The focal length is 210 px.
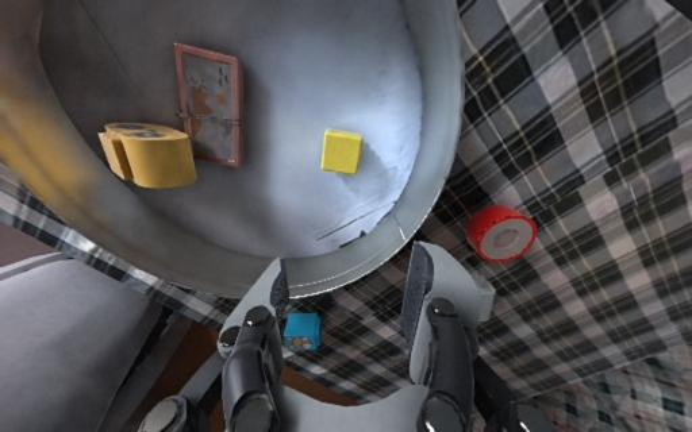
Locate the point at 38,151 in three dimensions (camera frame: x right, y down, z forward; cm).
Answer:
(-19.8, -4.1, 13.7)

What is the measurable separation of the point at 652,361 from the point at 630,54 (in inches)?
26.38

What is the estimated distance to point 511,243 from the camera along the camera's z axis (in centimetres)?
20.3

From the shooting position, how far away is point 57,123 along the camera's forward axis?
0.478 ft

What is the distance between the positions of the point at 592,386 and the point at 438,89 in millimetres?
757

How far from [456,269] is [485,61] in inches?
6.37

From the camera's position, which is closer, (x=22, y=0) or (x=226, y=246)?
(x=22, y=0)

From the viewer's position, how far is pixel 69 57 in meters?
0.14

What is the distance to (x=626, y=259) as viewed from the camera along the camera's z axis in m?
0.24

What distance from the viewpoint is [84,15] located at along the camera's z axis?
0.13 metres

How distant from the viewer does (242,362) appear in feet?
0.18

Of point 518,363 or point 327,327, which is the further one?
point 518,363

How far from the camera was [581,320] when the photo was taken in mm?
289

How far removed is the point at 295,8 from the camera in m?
0.14

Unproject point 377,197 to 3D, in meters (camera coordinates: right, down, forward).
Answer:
(0.029, -0.017, 0.193)

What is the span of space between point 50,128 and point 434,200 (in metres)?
0.26

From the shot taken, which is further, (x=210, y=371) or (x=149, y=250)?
(x=149, y=250)

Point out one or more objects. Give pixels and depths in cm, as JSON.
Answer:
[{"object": "yellow block", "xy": [345, 161], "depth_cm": 15.5}, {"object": "yellow toy", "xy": [143, 155], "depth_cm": 13.1}, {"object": "red cylinder", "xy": [496, 224], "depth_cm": 19.0}, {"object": "turquoise box", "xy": [299, 331], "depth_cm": 25.7}, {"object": "pink case", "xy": [200, 69], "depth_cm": 14.1}]
